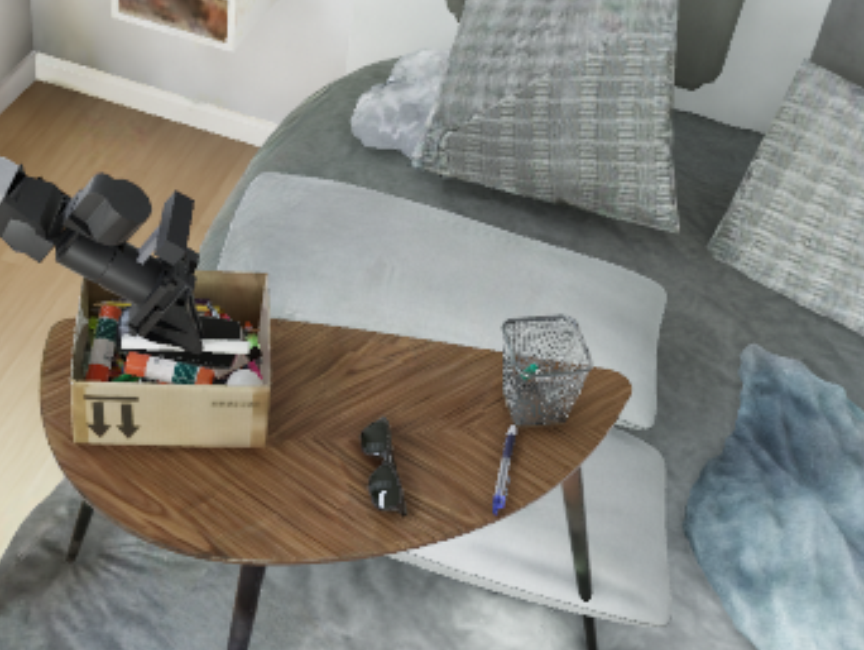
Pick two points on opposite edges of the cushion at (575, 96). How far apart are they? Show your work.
Actual size ≈ 46.2 cm
Edges: (437, 95), (673, 97)
Apparent size = √((673 − 437)² + (97 − 95)²) = 236 px
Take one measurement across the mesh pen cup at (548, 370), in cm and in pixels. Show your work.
Actual size ≈ 11.3 cm
Edges: (503, 372), (593, 369)
Apparent size = √((593 − 503)² + (372 − 369)²) = 90 px
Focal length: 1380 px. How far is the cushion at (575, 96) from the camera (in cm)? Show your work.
Depth = focal length × actual size / apparent size = 1380 × 46.2 / 236 = 270.2 cm
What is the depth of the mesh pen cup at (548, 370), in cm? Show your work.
Depth = focal length × actual size / apparent size = 1380 × 11.3 / 90 = 173.3 cm
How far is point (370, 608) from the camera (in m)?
2.058
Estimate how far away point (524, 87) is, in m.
2.645
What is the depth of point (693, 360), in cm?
250.1
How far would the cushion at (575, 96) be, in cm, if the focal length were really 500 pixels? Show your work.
Depth = focal length × actual size / apparent size = 500 × 46.2 / 236 = 97.9 cm
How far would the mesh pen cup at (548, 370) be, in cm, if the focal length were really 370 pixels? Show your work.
Depth = focal length × actual size / apparent size = 370 × 11.3 / 90 = 46.5 cm
